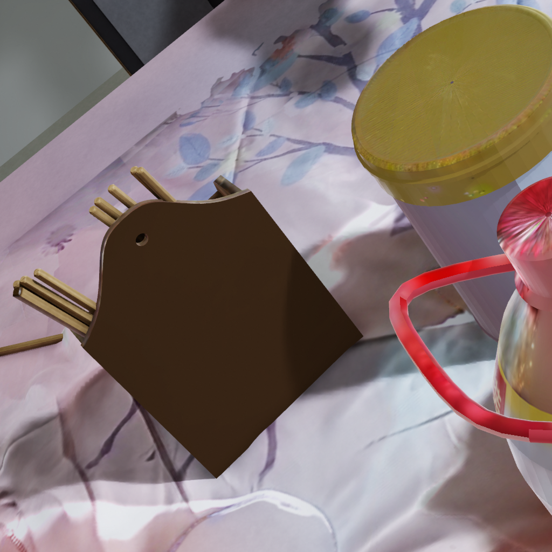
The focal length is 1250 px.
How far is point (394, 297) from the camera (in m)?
0.386
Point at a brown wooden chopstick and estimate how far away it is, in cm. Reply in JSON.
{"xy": [53, 339], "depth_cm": 103.2}
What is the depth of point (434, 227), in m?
0.702
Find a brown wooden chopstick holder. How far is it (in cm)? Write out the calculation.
Position in the image: (192, 328)
Opposite edges: (125, 389), (284, 234)
Size in the image = sqrt((284 - 125)^2 + (389 - 234)^2) = 222 px
True size ≈ 13.9 cm
Distance = focal length * true size / size in the image = 1250 * 13.9 / 222 = 78.3 cm
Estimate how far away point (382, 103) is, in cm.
71.3
